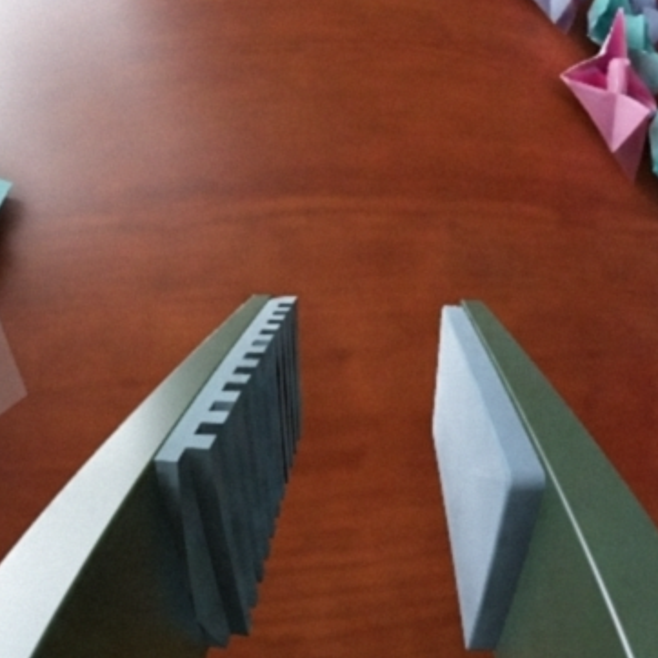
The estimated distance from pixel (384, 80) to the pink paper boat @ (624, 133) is 3.6 inches.
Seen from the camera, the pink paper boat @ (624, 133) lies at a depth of 6.2 inches.
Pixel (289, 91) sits 6.3 inches from the camera.
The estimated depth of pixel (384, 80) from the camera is 6.5 inches.
